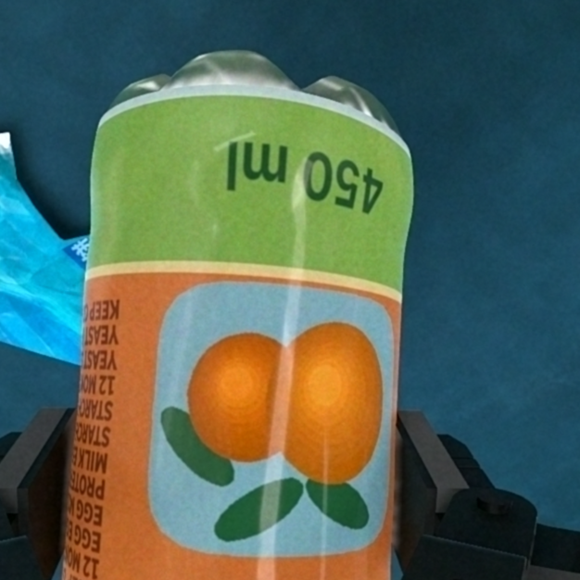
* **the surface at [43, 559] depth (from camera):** 12.3 centimetres.
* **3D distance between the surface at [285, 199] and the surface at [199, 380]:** 3.2 centimetres.
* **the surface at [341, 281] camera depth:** 12.8 centimetres.
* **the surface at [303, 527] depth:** 12.0 centimetres.
